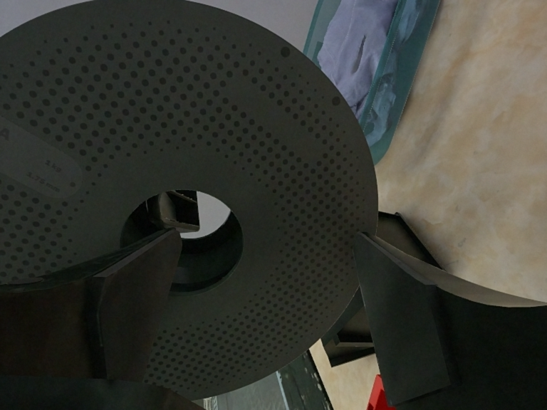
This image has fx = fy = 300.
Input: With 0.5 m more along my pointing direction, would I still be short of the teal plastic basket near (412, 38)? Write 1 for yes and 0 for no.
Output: 0
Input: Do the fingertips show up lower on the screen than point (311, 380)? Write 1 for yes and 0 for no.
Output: 0
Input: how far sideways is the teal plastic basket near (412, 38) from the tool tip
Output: right by 0.174 m
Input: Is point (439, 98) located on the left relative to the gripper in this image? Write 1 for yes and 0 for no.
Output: 0
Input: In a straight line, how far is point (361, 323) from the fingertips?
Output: 0.260 m
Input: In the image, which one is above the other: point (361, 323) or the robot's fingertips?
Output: the robot's fingertips
